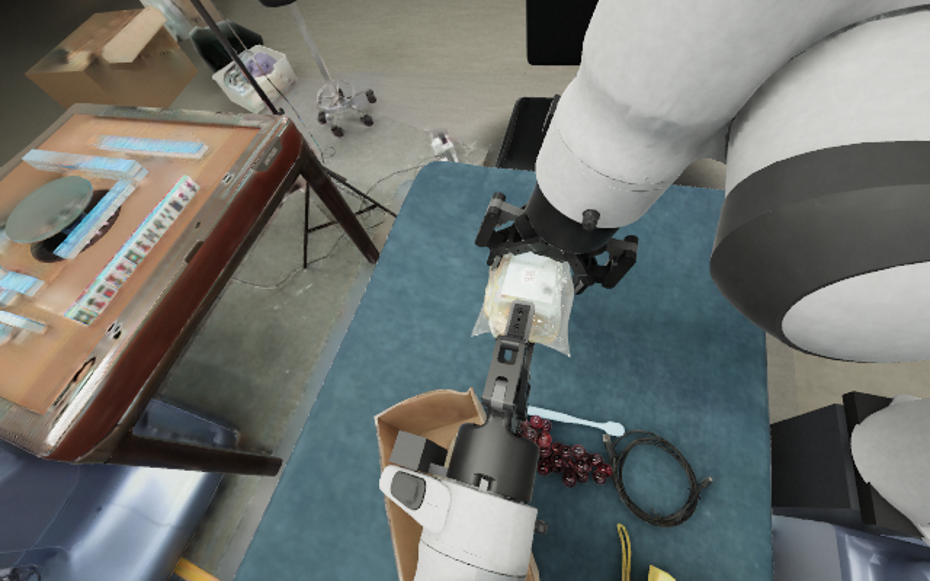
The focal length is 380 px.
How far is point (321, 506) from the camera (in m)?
0.598
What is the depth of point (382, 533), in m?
0.566
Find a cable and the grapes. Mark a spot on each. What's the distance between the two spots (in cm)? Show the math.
Cable: at (670, 522), depth: about 51.1 cm
Grapes: at (581, 472), depth: about 53.4 cm
Gap in the image plane: about 12.6 cm
Depth gap = 53.4 - 51.1 = 2.3 cm
Distance = sqrt(gap in the image plane^2 + depth gap^2) = sqrt(12.6^2 + 2.3^2) = 12.8 cm
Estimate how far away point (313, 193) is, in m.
2.067
